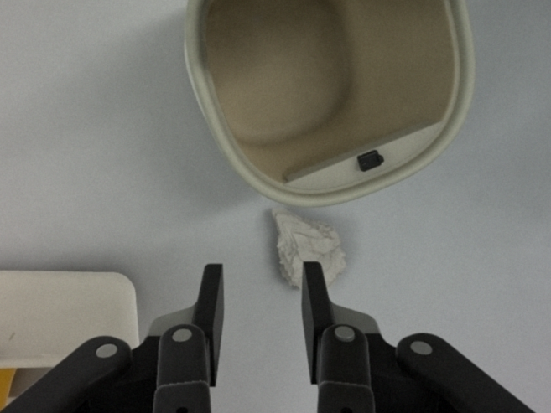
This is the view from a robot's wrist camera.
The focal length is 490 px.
Query: How far apart sideways are the gripper tips and the beige trash bin at (311, 7), and in what direction? In centimeters, please. Format: JSON Positive means left.
Result: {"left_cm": -3.5}
Query: Which ways, and how much each, should the gripper shift so its fingertips land on point (319, 178)? In centimeters, please. Format: JSON Count left and down and forward as positive.
Result: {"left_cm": -2.8, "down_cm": -1.5, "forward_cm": 7.2}
Query: From the fingertips, how would one move along the gripper's axes to arrive at point (448, 83)? In centimeters, please. Format: JSON Positive means left and down and forward.
Result: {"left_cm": -9.4, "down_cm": -5.7, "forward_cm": 9.7}
Query: How far would the fingers have to move in a straight line to touch the crumpled paper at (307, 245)? In centimeters, please. Format: JSON
Result: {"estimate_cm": 18.1}
